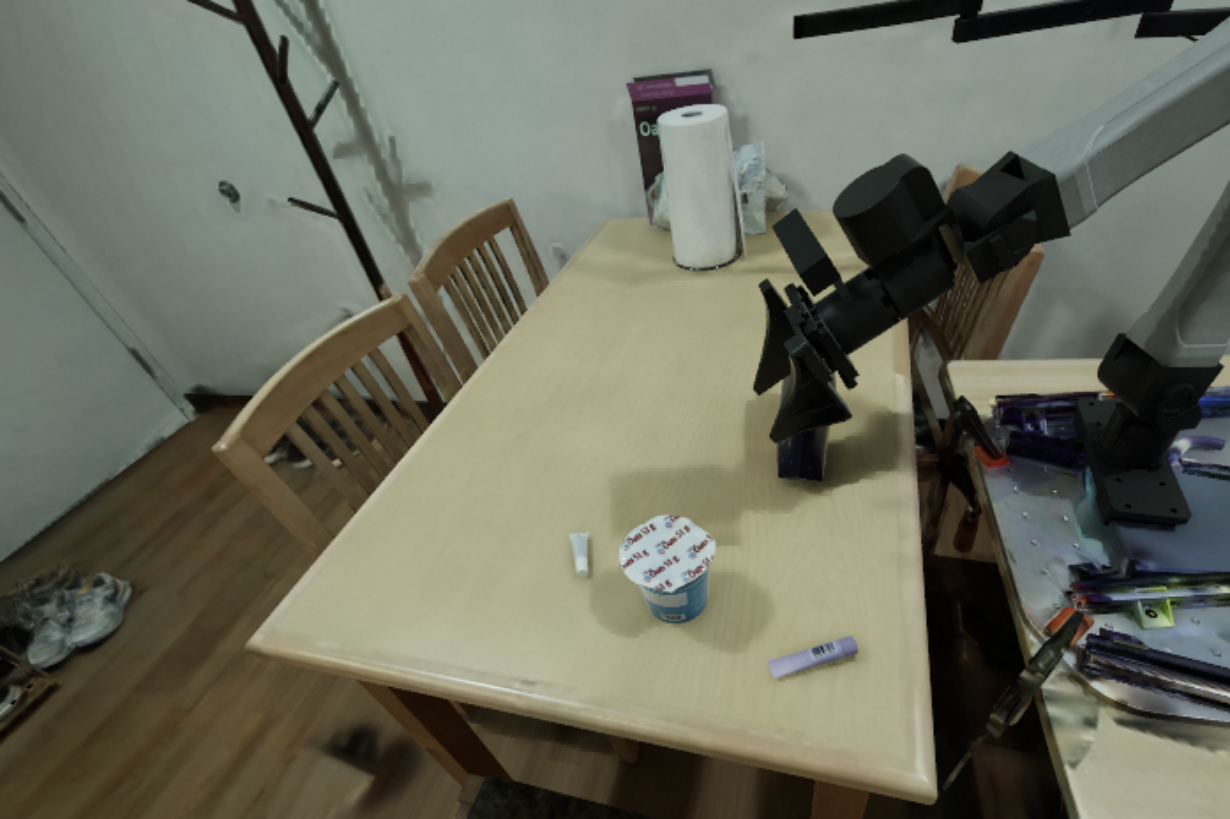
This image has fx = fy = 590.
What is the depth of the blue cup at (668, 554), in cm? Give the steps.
Physical size ~ 11.2 cm
Opposite edges: (647, 522), (704, 609)
Apparent size = sqrt((704 - 647)**2 + (609 - 522)**2) = 104 px
Depth = focal length * physical size / apparent size = 590 * 11.2 / 104 = 63.5 cm
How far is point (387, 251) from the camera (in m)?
1.834
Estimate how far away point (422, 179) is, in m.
1.643
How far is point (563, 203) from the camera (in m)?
1.599
